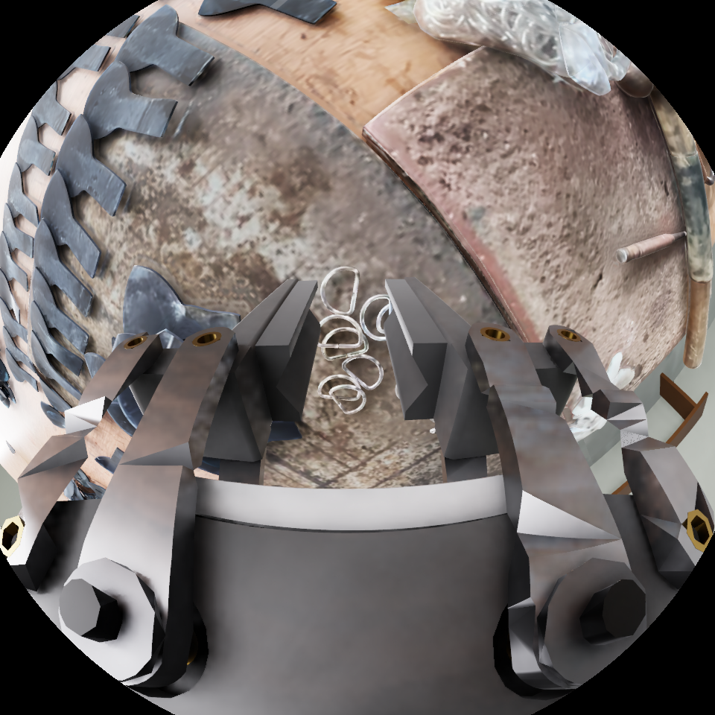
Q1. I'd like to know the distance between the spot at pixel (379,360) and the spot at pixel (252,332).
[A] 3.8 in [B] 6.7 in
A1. [A]

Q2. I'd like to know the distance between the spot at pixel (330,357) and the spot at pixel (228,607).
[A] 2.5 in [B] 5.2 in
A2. [B]

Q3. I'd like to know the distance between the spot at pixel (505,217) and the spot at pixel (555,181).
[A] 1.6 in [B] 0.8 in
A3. [A]

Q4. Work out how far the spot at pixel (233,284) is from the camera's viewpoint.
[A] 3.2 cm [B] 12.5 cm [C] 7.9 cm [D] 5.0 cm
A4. [B]

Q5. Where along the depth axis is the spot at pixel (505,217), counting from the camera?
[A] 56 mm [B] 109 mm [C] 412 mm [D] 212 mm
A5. [B]

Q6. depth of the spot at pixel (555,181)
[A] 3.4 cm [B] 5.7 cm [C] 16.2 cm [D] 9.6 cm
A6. [D]

